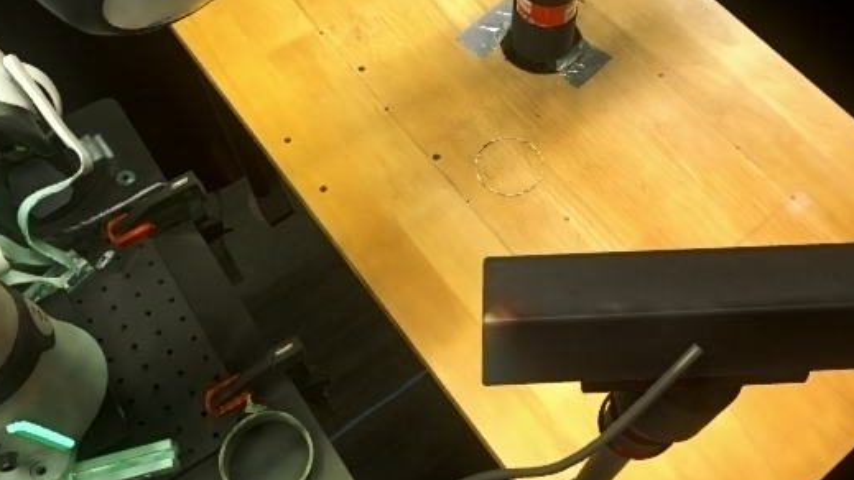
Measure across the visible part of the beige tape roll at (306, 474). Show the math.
True size ≈ 8.5 cm
Edge pixels: (227, 438), (309, 479)
Size in the image = √((309 − 227)² + (479 − 438)²) = 92 px
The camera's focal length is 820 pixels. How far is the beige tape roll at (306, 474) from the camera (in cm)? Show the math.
Depth = focal length × true size ÷ size in the image = 820 × 8.5 ÷ 92 = 75.8 cm
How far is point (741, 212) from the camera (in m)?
0.94
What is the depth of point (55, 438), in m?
0.71
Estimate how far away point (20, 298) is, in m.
0.67
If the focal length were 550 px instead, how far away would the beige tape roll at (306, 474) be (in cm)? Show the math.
Depth = focal length × true size ÷ size in the image = 550 × 8.5 ÷ 92 = 50.8 cm
